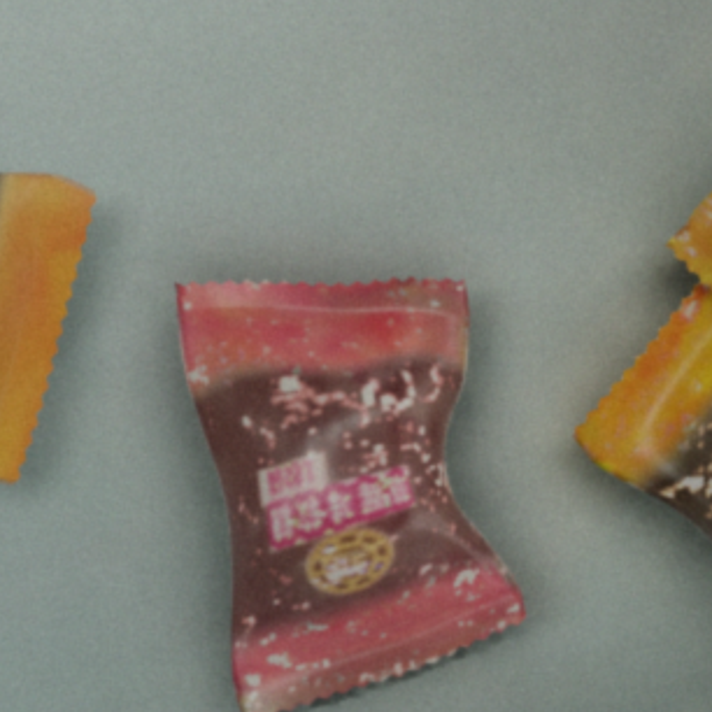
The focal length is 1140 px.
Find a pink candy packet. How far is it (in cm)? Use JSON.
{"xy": [333, 515], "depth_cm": 17.9}
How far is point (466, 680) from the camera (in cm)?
21.4
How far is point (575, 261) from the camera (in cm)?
20.6
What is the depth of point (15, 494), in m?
0.206
